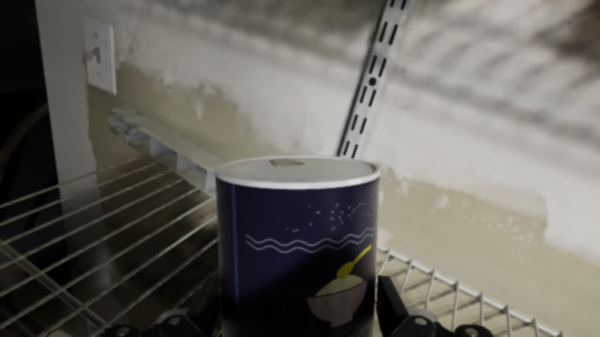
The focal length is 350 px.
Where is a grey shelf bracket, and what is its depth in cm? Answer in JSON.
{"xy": [197, 161], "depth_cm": 40.6}
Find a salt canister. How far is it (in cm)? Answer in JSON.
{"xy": [299, 286], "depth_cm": 14.9}
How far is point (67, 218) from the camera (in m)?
0.785
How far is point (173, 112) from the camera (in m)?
0.521
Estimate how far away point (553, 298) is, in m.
0.361
